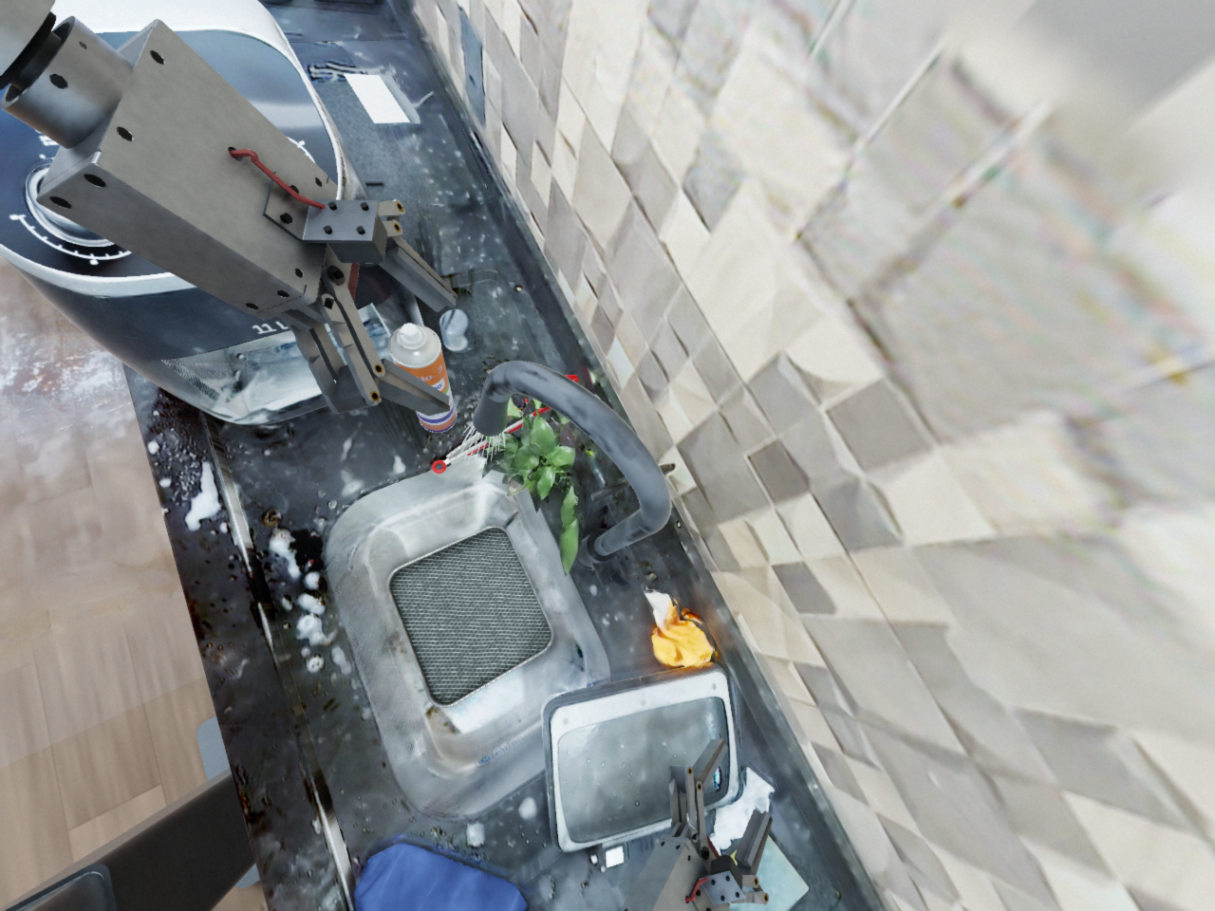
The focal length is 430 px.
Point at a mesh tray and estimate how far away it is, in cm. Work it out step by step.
Position in the image: (441, 617)
Edges: (438, 548), (498, 680)
Size in the image = sqrt((498 - 438)^2 + (680 - 548)^2) = 145 px
Physical size: about 25.6 cm
Depth = focal length * physical size / size in the image = 430 * 25.6 / 145 = 75.9 cm
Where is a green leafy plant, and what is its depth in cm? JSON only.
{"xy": [543, 469], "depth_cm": 56.2}
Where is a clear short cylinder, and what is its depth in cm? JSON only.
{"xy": [465, 339], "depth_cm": 70.6}
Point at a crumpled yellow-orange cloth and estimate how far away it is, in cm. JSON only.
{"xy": [673, 637], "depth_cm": 61.8}
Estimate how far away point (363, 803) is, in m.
0.518
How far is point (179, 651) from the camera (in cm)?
122.4
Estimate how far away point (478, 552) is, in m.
0.808
